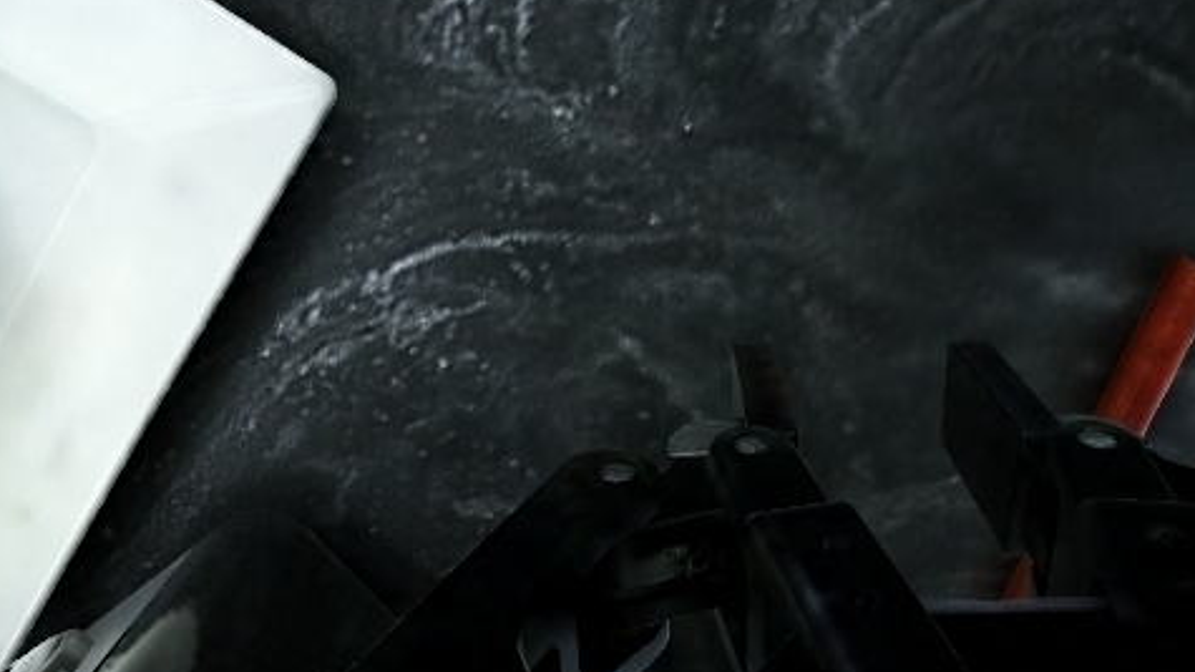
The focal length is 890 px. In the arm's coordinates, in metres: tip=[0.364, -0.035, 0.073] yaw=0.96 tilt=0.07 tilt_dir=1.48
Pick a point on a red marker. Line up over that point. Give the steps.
Red marker: pixel (1143, 353)
Going straight down, the gripper lands at: (802, 303)
Gap right in the picture ≈ 0.082 m
Gap up in the picture ≈ -0.014 m
Picture right, in the arm's axes = (cos(yaw), sin(yaw)) = (cos(0.96), sin(0.96)) = (0.574, 0.819)
Picture up, in the arm's axes = (-sin(yaw), cos(yaw)) = (-0.819, 0.574)
Move = gap right × picture right + gap up × picture up = 0.082 × (0.574, 0.819) + (-0.014) × (-0.819, 0.574) = (0.059, 0.059) m
Goal = tip + move = (0.364, -0.035) + (0.059, 0.059) = (0.423, 0.024) m
Length of the move = √(0.059² + 0.059²) = 0.083 m
Lined up before moving (within 0.02 m)? 0.083 ≥ 0.02, so no
